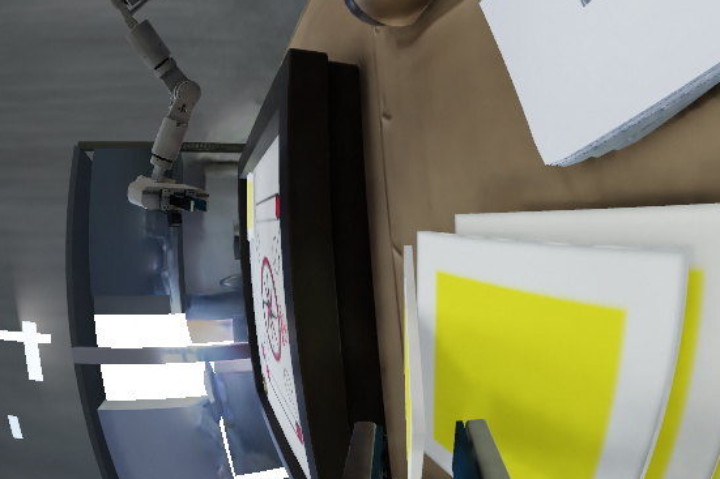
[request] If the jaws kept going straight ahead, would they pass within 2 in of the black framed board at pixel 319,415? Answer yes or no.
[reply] No
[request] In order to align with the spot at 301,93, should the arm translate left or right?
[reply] To reach the spot at 301,93, the hand has to go left.
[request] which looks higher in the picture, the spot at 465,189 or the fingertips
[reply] The spot at 465,189 is higher in the picture.
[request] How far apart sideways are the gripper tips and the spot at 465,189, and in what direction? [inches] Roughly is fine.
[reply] The left/right displacement of the spot at 465,189 relative to the tool tip is 1 in right.
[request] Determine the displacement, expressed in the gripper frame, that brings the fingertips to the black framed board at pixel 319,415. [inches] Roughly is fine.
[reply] The hand-frame displacement from the fingertips to the black framed board at pixel 319,415 is 3 in left, 3 in down and 5 in forward.
